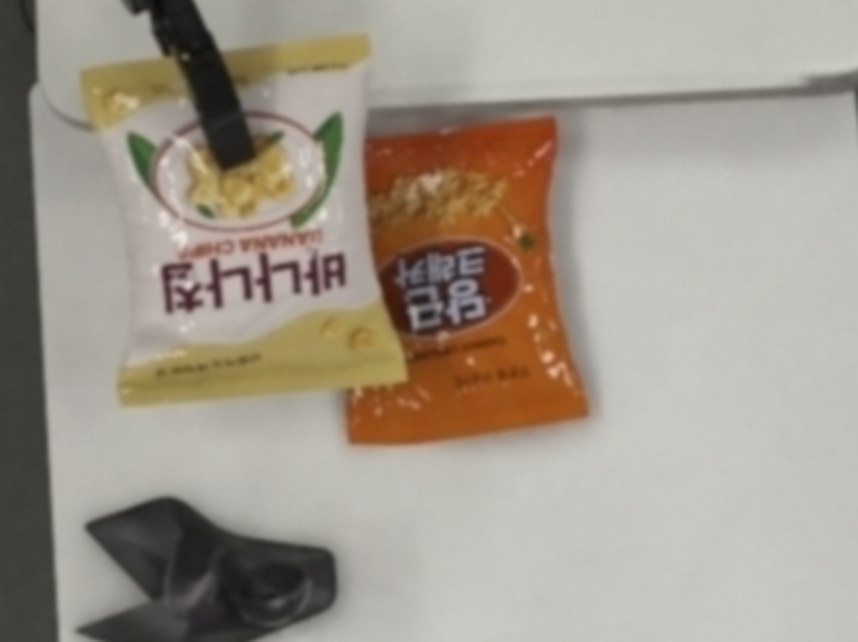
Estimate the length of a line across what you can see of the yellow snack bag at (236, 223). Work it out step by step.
True span ≈ 15.9 cm
Opposite edges: (125, 236), (366, 209)
Apparent span = sqrt((366 - 125)^2 + (236 - 209)^2) = 243 px
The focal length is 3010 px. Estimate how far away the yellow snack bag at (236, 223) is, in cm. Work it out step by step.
Depth = focal length * true span / apparent span = 3010 * 15.9 / 243 = 197.0 cm
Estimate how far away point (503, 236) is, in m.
2.092
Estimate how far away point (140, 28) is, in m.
2.133
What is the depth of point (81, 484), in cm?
210.0
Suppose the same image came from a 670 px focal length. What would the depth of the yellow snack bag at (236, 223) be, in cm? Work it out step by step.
Depth = focal length * true span / apparent span = 670 * 15.9 / 243 = 43.8 cm
